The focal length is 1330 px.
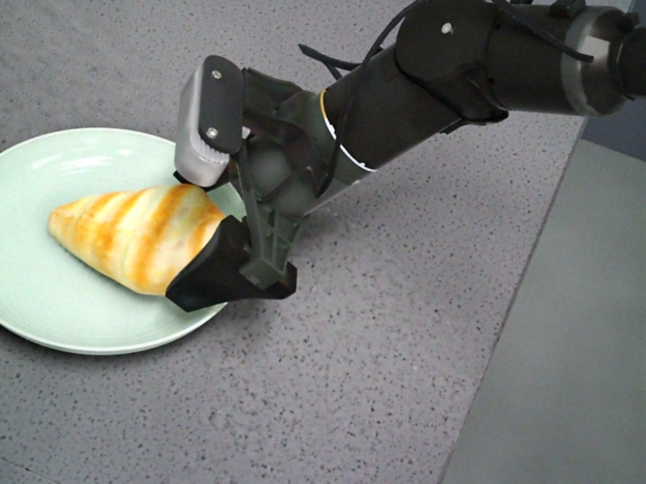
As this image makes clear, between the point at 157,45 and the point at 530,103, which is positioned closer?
the point at 530,103

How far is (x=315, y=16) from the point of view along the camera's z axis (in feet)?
3.55

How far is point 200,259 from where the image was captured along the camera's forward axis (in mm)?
779

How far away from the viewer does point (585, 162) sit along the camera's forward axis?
7.462 ft

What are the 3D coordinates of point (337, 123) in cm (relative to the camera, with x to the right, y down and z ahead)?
(0.8, -6.8, 75.4)

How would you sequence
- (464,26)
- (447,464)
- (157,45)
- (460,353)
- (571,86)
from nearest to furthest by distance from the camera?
(571,86) → (464,26) → (447,464) → (460,353) → (157,45)

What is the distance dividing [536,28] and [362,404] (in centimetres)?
27.4

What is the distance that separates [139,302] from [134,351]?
0.177 ft

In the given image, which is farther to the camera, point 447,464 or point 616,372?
point 616,372

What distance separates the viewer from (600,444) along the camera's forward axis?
1.88 meters

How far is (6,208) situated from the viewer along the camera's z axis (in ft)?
2.91

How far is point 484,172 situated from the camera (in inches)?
38.72

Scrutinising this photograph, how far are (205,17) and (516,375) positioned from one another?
1028 millimetres

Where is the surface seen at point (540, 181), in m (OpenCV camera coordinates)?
(0.161, -0.045, 0.985)

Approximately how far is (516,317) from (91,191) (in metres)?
1.20

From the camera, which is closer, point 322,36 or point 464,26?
point 464,26

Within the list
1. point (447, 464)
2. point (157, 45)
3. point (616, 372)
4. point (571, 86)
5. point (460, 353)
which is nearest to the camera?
point (571, 86)

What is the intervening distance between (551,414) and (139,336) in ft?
3.85

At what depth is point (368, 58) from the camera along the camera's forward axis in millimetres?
706

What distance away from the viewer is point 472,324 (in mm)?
882

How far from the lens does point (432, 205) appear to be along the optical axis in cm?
95.3

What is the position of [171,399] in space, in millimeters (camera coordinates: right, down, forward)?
(-93, 96, 810)

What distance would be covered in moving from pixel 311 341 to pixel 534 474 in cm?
105.1
